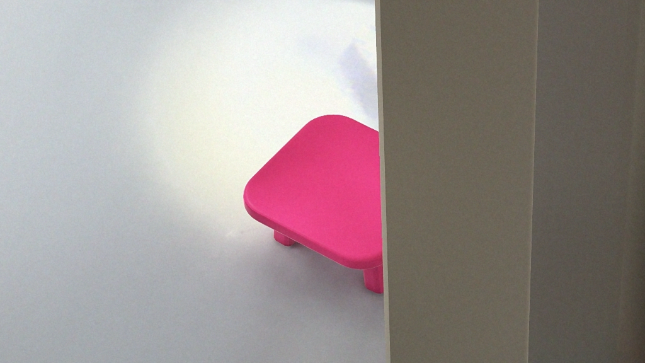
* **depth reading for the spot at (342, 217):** 4.44 m.
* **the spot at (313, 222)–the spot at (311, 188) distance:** 0.08 m.
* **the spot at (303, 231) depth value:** 4.42 m.
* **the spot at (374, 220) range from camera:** 4.43 m.
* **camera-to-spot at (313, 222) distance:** 4.43 m.
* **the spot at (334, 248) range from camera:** 4.39 m.
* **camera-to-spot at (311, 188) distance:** 4.49 m.
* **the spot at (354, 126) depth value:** 4.59 m.
